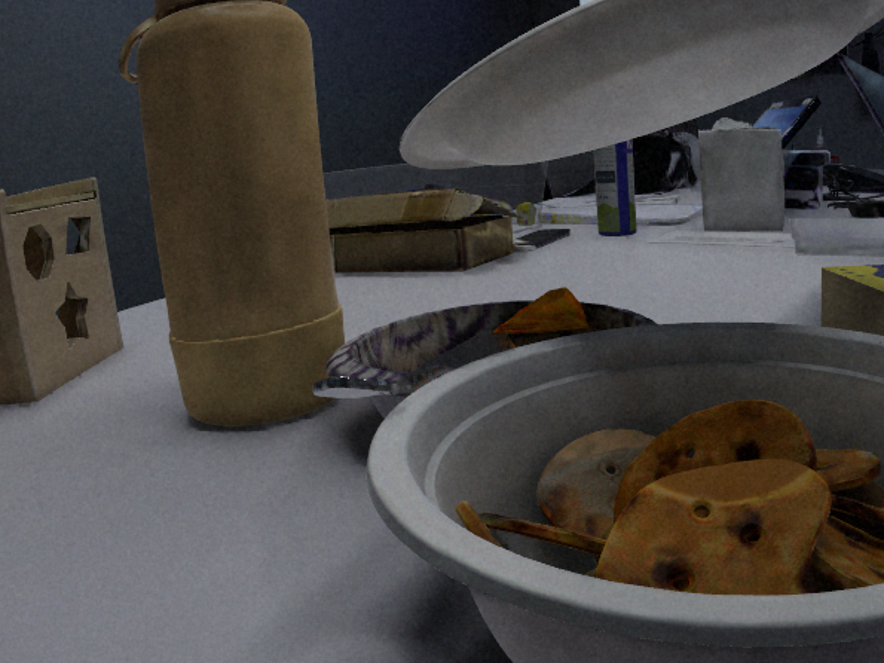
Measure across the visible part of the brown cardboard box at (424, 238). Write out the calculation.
True span ≈ 8.8 cm
Edge pixels: (424, 188), (425, 271)
Span in pixels = sqrt((425 - 424)^2 + (271 - 188)^2) = 83 px
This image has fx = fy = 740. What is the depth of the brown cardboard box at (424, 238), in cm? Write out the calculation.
Distance from the camera = focal length * true span / span in pixels = 740 * 8.8 / 83 = 78.5 cm
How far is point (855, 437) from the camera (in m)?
0.197
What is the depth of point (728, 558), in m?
0.123
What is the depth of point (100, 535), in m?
0.243
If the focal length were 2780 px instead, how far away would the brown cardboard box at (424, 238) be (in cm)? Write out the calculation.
Distance from the camera = focal length * true span / span in pixels = 2780 * 8.8 / 83 = 294.7 cm
